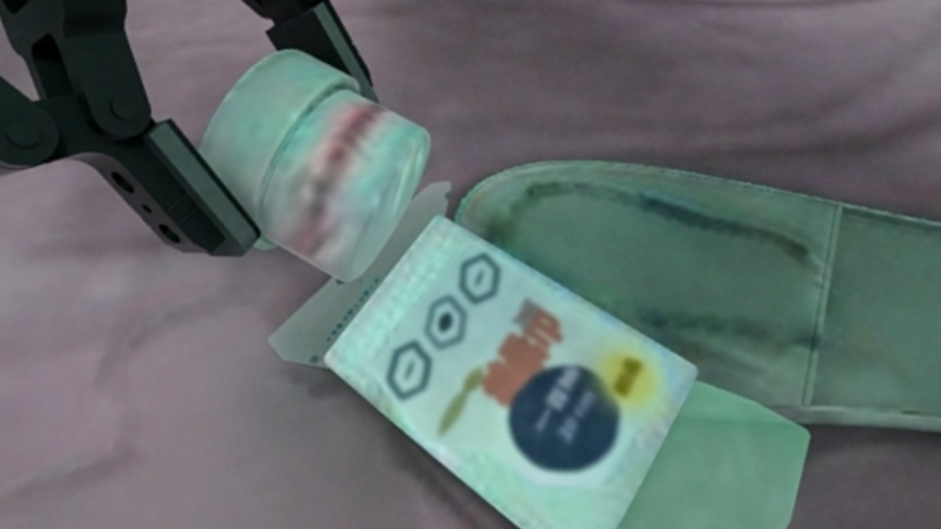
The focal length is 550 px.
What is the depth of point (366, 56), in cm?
33.7
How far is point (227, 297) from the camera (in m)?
0.228
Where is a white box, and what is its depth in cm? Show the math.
Pixel: (523, 403)
Edges: (484, 498), (611, 315)
Apparent size = √((611 - 484)² + (498 - 315)²) = 223 px
Actual size ≈ 7.0 cm
Depth = focal length · actual size / apparent size = 550 · 7.0 / 223 = 17.3 cm
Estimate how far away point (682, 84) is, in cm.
29.5
